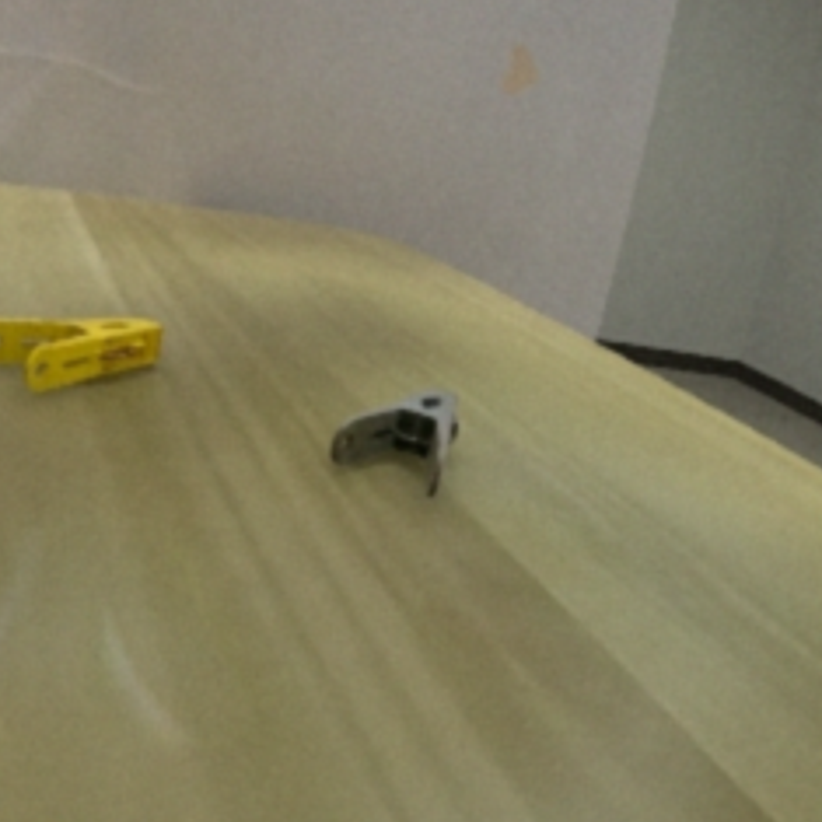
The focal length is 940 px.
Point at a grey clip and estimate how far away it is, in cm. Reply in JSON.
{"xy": [428, 438], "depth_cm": 24.0}
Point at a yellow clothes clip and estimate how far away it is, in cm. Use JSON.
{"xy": [134, 337], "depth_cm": 26.3}
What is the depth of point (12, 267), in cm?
36.4
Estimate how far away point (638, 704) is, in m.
0.148
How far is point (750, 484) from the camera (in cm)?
27.9
